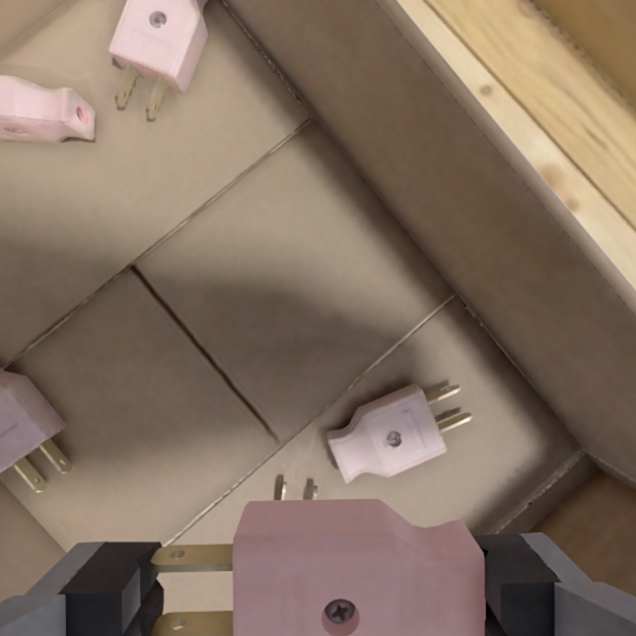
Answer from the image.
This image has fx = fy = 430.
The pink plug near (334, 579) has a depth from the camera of 72 mm.
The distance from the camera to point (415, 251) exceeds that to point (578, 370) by 50 mm.
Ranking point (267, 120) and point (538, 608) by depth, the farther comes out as point (267, 120).
